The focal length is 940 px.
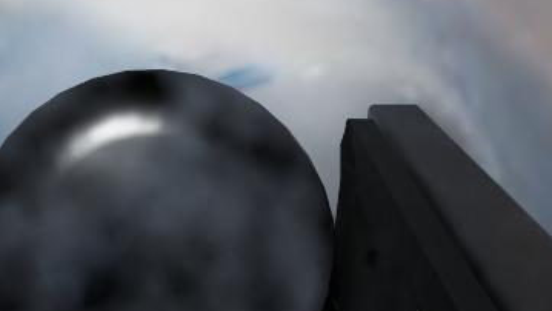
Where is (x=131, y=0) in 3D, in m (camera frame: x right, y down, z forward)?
(-0.014, -0.015, 0.094)

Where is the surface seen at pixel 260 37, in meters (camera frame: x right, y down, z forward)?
(-0.002, -0.012, 0.094)

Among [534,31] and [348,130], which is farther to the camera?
[534,31]

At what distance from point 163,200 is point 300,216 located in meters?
0.010

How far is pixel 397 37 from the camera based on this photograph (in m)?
0.095

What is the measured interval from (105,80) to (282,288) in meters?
0.021

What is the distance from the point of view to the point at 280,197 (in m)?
0.071

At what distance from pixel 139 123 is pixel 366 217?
0.061 feet

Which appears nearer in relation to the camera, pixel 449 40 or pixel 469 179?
pixel 469 179

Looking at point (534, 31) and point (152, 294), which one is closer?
point (152, 294)

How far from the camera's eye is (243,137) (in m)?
0.072

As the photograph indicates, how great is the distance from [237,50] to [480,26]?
24 mm

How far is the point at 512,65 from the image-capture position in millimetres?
95

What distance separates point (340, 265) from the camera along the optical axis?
2.96 inches

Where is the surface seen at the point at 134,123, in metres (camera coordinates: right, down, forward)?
(-0.011, -0.002, 0.071)

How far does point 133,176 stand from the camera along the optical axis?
7.0 centimetres

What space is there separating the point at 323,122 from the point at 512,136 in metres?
0.018

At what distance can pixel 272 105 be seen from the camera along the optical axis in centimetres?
9.3

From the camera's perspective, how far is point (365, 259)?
2.60 inches

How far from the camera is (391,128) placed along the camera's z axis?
0.071 meters
